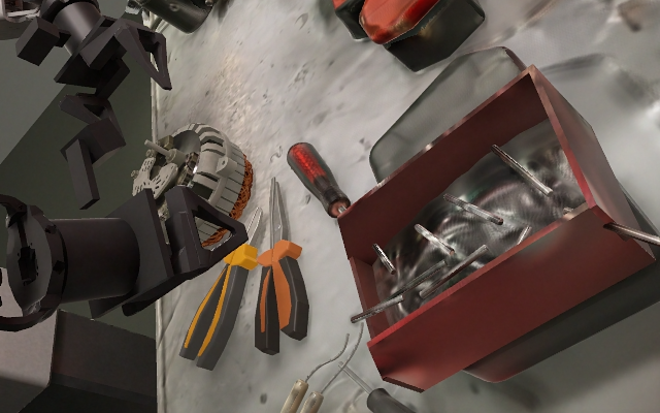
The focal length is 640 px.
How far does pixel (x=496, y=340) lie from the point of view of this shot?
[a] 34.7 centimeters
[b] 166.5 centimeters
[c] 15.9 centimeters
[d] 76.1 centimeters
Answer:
a
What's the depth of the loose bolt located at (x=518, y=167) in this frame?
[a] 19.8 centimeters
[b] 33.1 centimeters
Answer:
b
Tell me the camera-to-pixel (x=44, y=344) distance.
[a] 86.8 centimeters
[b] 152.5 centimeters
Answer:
a
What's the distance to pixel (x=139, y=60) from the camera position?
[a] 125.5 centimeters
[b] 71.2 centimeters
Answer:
b
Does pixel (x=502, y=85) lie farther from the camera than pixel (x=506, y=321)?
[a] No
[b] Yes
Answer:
b
